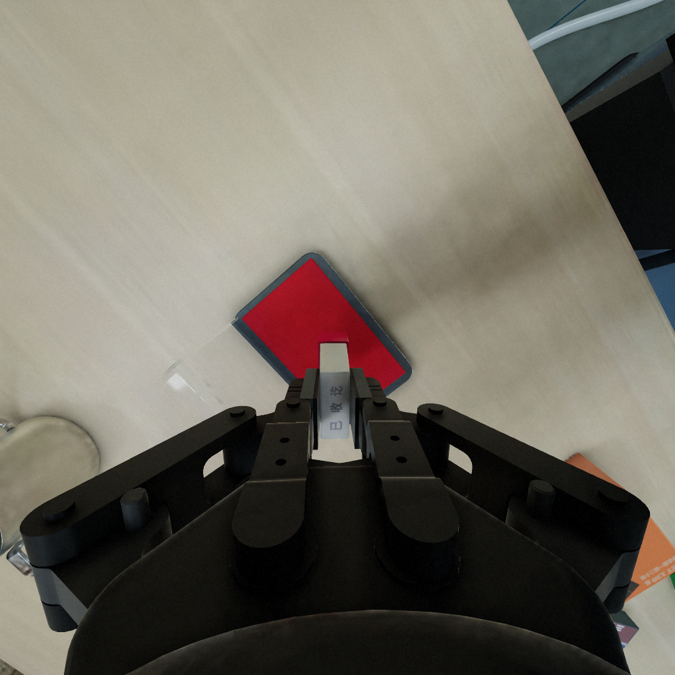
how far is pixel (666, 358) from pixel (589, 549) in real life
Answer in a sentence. The segment joining pixel (589, 549) and pixel (666, 358) has a length of 0.298 meters.
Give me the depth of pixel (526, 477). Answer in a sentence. The range from the camera to pixel (526, 477) is 0.076 meters.
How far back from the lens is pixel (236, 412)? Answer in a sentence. In camera coordinates, pixel (236, 412) has a depth of 0.102 meters.
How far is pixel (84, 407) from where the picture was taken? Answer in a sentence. The range from the camera to pixel (84, 407) is 0.257 meters.
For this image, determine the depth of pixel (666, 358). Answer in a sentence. In camera coordinates, pixel (666, 358) has a depth of 0.261 meters.
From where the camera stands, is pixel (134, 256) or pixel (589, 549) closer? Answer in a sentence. Between pixel (134, 256) and pixel (589, 549), the one that comes first in depth is pixel (589, 549).
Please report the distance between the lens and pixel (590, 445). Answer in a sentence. Pixel (590, 445) sits 0.279 meters from the camera.
